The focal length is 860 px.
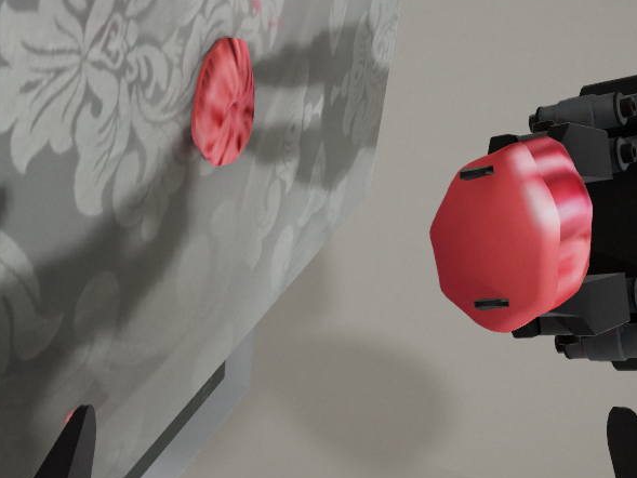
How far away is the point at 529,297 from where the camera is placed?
17.5cm

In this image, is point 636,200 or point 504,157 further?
point 636,200

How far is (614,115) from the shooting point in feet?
0.754

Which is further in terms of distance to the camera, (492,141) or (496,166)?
(492,141)

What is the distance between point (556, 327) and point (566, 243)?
0.045m

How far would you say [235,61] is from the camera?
32.7cm

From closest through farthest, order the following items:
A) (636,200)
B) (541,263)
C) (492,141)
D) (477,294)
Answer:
(541,263) < (477,294) < (492,141) < (636,200)

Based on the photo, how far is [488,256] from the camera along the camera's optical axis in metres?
0.187

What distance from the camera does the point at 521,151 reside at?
6.93 inches

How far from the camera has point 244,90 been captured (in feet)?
1.112

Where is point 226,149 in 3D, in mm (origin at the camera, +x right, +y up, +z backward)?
(-37, 36, -341)

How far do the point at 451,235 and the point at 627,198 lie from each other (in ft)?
0.264

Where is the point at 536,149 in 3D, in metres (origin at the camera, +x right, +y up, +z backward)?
(0.044, 0.018, -0.175)

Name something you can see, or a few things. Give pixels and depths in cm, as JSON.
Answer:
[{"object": "coral rosette", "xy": [229, 114], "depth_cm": 33.9}]

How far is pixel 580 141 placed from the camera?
208 mm

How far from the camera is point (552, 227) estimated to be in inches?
6.66

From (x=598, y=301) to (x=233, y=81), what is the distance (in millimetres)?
174
